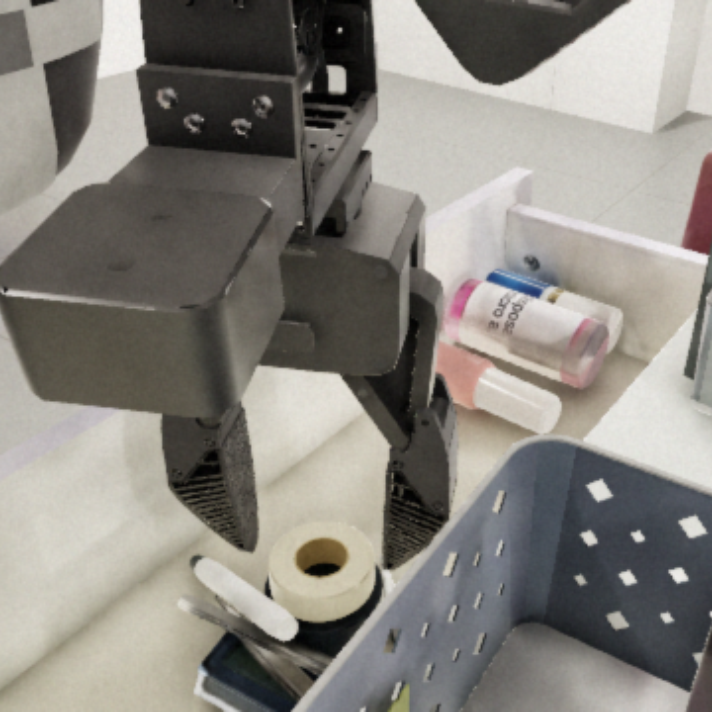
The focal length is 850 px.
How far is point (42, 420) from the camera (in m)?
1.859
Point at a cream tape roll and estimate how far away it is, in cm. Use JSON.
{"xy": [289, 578], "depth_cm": 37.2}
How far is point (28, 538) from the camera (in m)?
0.364
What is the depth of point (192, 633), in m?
0.407
